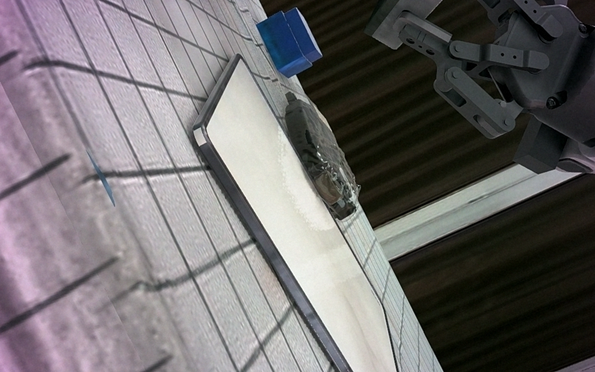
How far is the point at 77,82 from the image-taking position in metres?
0.241

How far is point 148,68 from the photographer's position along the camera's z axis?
0.325m

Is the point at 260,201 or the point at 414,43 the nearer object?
the point at 260,201

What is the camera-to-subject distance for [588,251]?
118.8cm

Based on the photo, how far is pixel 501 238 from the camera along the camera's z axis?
1.181 m

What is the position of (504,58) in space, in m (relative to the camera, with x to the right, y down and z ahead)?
(0.140, -0.087, 0.416)

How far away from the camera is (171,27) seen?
40.3cm

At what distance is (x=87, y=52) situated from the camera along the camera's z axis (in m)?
0.263

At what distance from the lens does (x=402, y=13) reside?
0.418 metres

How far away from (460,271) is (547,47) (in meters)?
0.836

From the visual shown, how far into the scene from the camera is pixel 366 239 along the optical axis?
81.4 centimetres

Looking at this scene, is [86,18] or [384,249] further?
[384,249]

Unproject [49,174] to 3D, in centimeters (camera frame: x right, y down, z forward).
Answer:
(-9.3, -0.4, 22.8)

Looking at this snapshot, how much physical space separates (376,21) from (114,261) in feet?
0.972

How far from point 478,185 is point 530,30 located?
765mm

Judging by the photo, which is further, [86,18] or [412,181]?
[412,181]

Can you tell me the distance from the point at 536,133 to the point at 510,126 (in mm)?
89
